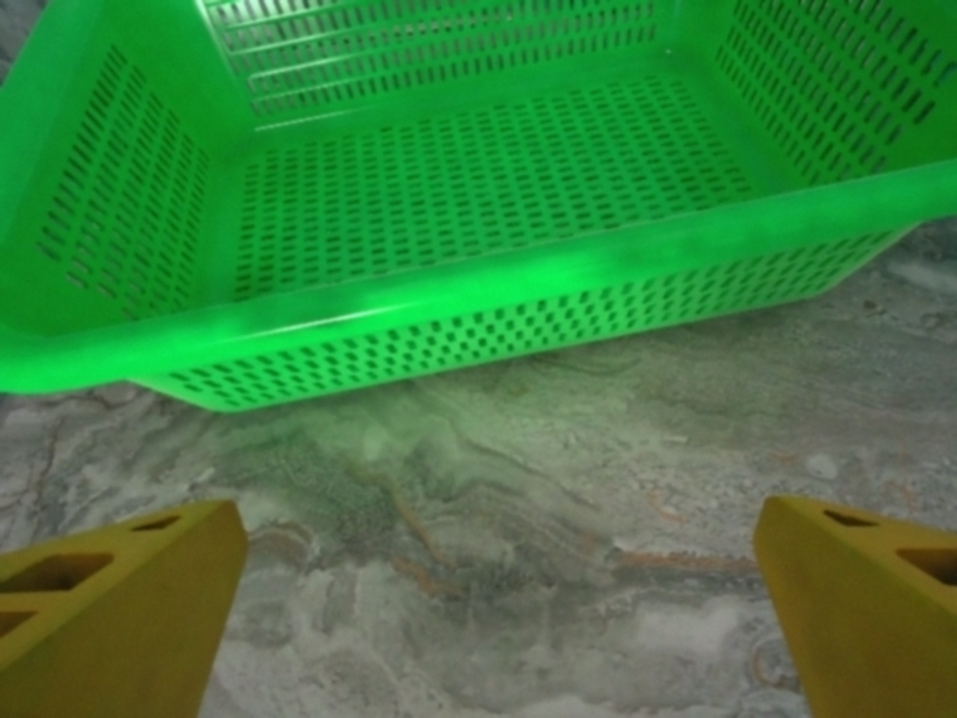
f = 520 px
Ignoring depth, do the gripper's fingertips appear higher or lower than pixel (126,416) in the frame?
lower
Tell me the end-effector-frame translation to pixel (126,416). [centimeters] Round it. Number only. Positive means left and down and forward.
17, 6, 13
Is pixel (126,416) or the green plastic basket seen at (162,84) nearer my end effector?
pixel (126,416)
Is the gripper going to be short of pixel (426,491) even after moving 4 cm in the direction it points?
yep
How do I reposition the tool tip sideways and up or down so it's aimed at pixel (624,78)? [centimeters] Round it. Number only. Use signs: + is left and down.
-8, -7
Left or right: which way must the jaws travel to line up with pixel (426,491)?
left
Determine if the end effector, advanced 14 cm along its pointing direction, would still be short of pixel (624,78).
yep
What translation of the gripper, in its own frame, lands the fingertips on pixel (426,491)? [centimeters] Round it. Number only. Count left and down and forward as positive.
3, 7, 9
